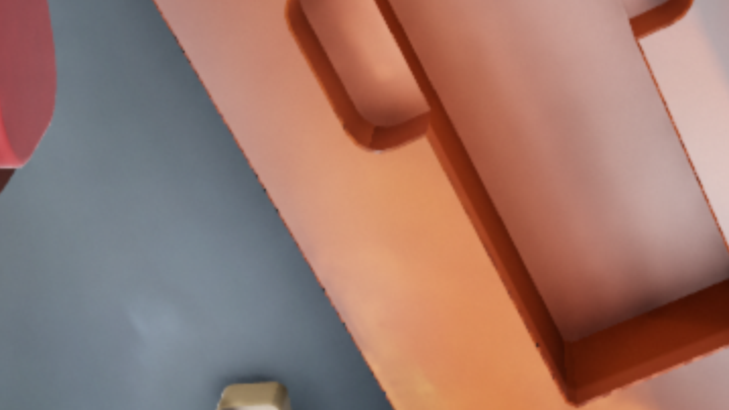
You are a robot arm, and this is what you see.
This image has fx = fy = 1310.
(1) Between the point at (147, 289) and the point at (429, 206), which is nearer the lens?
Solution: point at (429, 206)
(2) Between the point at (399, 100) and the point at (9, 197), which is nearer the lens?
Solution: point at (399, 100)
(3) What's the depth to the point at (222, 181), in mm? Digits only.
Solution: 288
